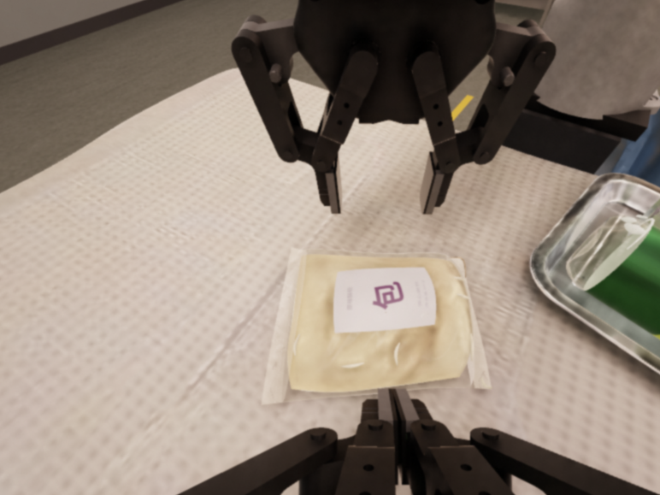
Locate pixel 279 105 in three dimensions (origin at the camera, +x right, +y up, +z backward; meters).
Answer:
(-0.020, 0.066, -0.150)

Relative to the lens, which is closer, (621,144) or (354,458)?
(354,458)

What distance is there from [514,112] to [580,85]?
0.292 metres

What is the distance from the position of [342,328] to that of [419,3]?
0.491 feet

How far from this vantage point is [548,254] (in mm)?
201

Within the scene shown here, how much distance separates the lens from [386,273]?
179 mm

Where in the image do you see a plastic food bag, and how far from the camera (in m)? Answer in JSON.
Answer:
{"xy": [364, 322], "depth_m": 0.160}

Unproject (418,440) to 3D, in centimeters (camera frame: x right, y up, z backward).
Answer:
(2.8, -5.9, -7.7)

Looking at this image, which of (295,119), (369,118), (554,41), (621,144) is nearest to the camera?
(369,118)

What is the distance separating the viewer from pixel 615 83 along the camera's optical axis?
292 mm

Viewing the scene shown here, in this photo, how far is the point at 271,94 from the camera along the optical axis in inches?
5.76

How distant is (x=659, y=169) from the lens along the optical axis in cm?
32.9

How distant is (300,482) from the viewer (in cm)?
8.0

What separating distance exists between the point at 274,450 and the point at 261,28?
16.0 centimetres

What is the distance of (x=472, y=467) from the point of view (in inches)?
2.20

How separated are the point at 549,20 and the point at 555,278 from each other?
1.081 ft

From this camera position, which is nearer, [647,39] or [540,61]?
[540,61]

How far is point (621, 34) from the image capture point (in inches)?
10.64
